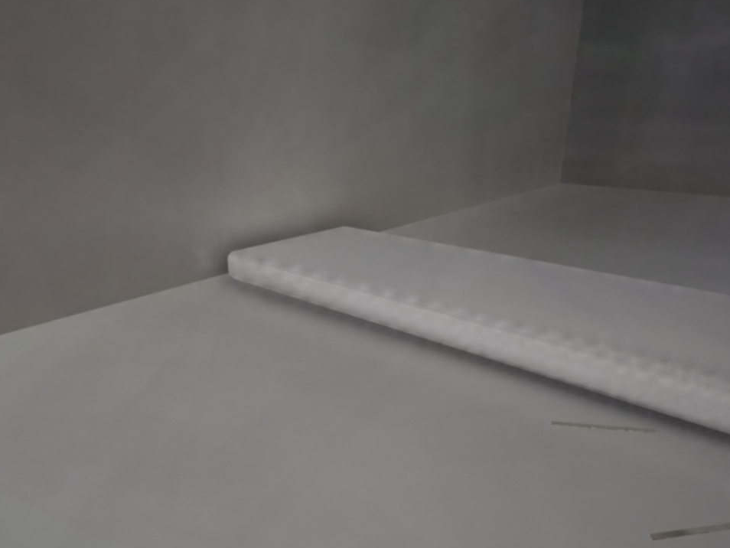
Input: Depth reading at the white slab at (506, 298)?
Output: Depth: 10.1 cm.
Input: depth of the spot at (702, 203)
Output: Roughly 29.5 cm from the viewpoint.
Input: The spot at (106, 97) or the spot at (22, 406): which one is nearer the camera?
Output: Pretty sure it's the spot at (22, 406).
Input: If you stretched a string from the spot at (106, 97) straight to the white slab at (506, 298), how long would it be?
Output: Roughly 9.5 cm in a straight line.
Input: depth of the spot at (118, 204) relative to the spot at (37, 412), how much more
Output: The spot at (118, 204) is farther by 4.0 cm.
Input: What's the range from the camera to the spot at (695, 3)?
Output: 31.8 cm.
